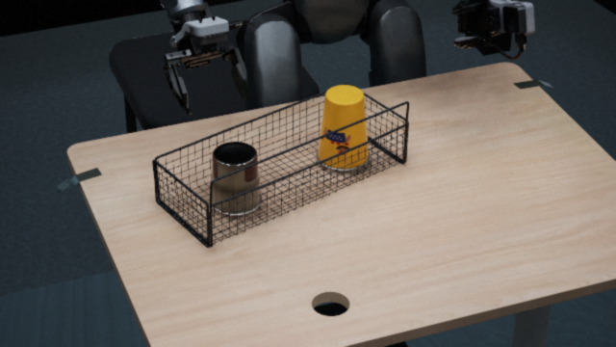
Q: Which of the spot at pixel column 249, row 51 and the spot at pixel column 541, row 284 is the camera farther from? Tell me briefly.
A: I'd go with the spot at pixel column 249, row 51.
Q: How much distance separates the camera from the black wire basket seen at column 207, row 243? (in metres) Tell me briefly.
A: Approximately 1.98 m.
Q: Who's farther from the camera here, the spot at pixel column 491, row 90 or the spot at pixel column 567, row 220? Tell me briefly.
A: My answer is the spot at pixel column 491, row 90.
Q: The spot at pixel column 343, row 166 — depth? (in metres) Tell me briefly.
A: It's about 2.13 m away.
Q: How far away from the viewer does the spot at pixel column 329, row 337 sit? (in metres) Tell me briefly.
A: About 1.82 m.
Q: How far from the spot at pixel column 343, row 166 is the black wire basket seen at column 207, row 243? (in metres) Tell me briefly.
A: 0.27 m or so.
Q: 0.9 m: is the spot at pixel column 279, row 226 farther than that from the camera? Return a boolean.
A: True
